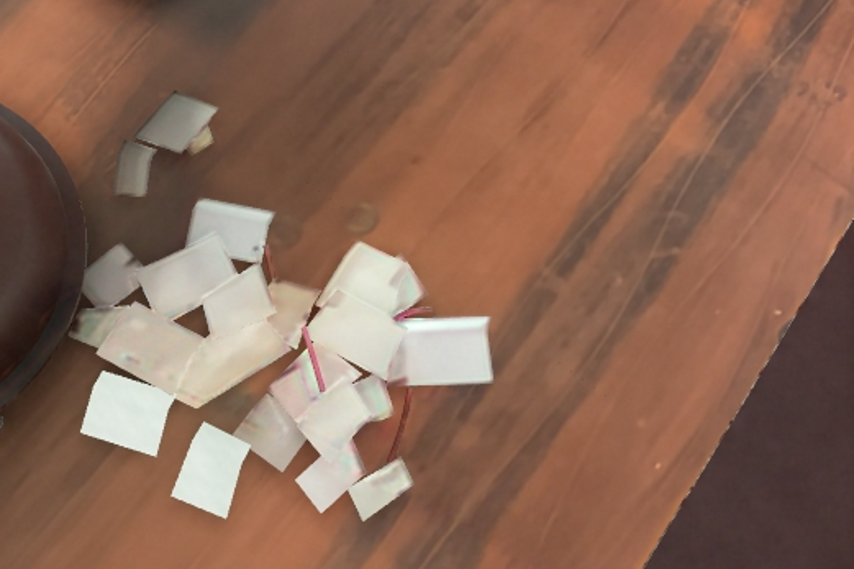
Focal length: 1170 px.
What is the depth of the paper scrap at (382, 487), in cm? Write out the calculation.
True size ≈ 2.1 cm
Endpoints: (355, 504), (408, 472)
Size in the image = sqrt((408 - 355)^2 + (504 - 472)^2) = 62 px
Depth = focal length * true size / size in the image = 1170 * 2.1 / 62 = 39.6 cm
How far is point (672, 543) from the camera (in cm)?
86.6
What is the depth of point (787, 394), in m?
0.918
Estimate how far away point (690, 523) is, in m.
0.873
